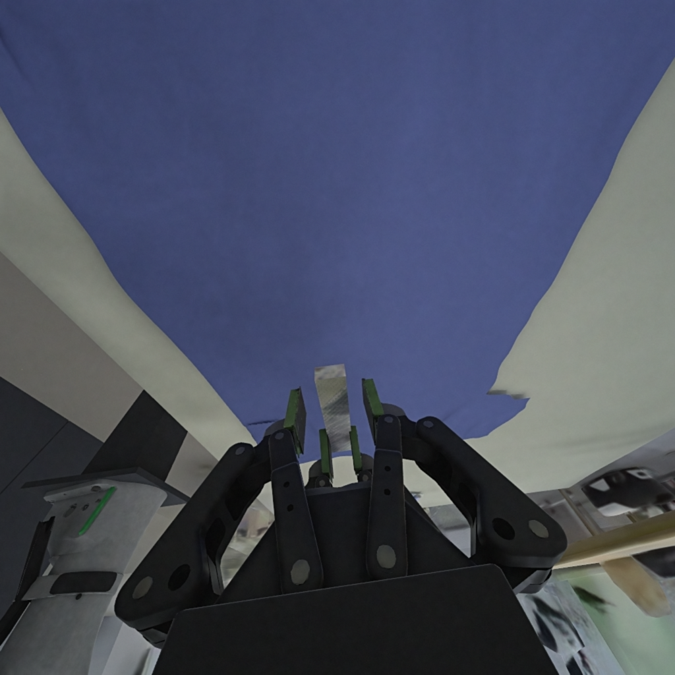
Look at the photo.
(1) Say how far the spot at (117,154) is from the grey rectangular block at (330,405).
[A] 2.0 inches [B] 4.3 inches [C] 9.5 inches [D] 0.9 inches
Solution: [C] 9.5 inches
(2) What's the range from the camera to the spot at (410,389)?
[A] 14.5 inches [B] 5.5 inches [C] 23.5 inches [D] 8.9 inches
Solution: [A] 14.5 inches
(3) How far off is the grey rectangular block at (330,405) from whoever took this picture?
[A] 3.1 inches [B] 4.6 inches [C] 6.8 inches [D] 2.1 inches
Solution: [C] 6.8 inches
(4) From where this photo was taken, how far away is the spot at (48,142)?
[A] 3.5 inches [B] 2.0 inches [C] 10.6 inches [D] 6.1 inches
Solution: [D] 6.1 inches
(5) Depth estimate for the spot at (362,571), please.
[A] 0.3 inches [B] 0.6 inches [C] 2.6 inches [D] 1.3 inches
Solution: [C] 2.6 inches
